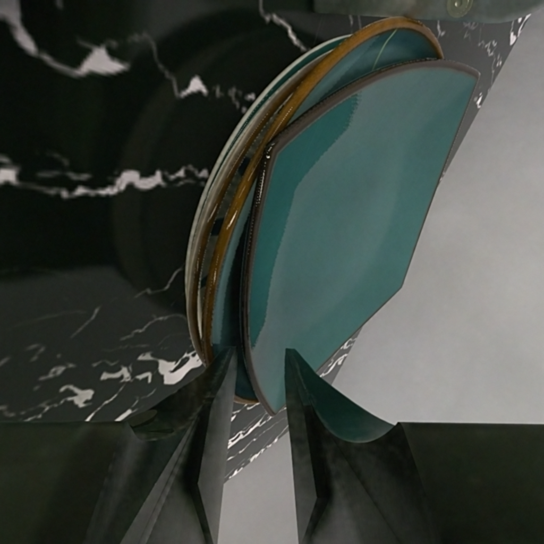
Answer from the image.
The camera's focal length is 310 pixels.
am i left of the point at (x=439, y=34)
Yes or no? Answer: Yes
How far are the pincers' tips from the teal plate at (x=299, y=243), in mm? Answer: Roughly 54mm.
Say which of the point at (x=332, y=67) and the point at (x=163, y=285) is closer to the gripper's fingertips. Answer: The closer one is the point at (x=163, y=285).
